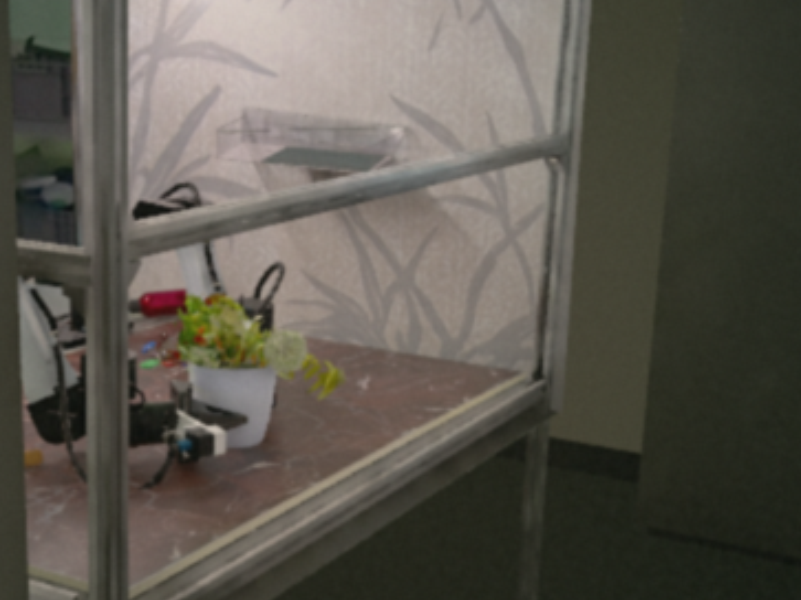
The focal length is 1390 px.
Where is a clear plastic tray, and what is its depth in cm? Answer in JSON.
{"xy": [374, 142], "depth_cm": 249.5}
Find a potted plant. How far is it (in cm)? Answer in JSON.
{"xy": [252, 360], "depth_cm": 196.9}
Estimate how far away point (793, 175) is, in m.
3.25
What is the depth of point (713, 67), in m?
3.30
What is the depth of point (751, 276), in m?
3.36
